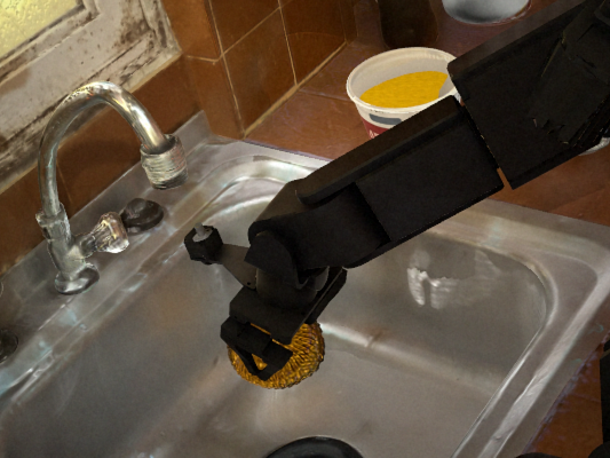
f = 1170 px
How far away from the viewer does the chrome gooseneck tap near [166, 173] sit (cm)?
about 88.8 cm
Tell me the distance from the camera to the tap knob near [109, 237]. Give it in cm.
about 105.8 cm
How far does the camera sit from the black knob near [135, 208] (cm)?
about 113.3 cm
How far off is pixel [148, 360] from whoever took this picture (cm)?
about 110.8 cm
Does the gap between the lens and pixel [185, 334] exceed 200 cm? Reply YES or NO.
NO
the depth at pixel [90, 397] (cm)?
about 105.6 cm
